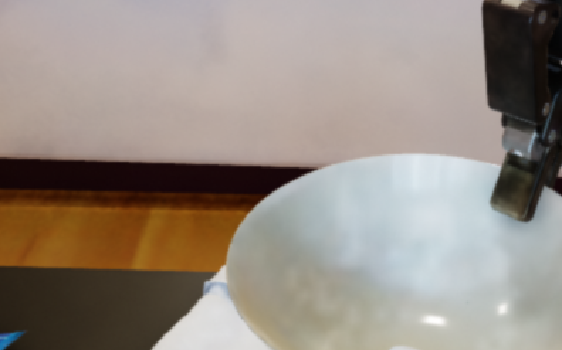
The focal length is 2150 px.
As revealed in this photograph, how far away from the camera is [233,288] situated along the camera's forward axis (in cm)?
91.6

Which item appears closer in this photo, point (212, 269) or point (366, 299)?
point (366, 299)

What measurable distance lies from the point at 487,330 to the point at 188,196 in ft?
5.44

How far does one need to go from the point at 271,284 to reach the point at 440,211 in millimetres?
92

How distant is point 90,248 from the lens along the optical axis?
8.256 feet

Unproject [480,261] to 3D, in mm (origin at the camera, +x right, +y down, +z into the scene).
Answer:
(91, 40, 982)

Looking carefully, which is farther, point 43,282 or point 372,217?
point 43,282

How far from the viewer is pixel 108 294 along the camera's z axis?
1.08m

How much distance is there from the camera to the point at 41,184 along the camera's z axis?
262.9cm

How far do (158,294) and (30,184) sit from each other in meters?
1.58

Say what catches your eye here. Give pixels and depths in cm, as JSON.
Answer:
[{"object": "bowl", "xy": [382, 228], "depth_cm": 99.1}]

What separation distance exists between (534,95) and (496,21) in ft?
0.12

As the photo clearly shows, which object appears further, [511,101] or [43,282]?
[43,282]

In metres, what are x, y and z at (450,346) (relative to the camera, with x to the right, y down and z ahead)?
(0.076, 0.077, 0.964)

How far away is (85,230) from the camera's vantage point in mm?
2552

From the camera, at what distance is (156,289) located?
1.08 meters

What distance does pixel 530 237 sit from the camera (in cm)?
97.1

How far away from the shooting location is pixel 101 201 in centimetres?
260.6
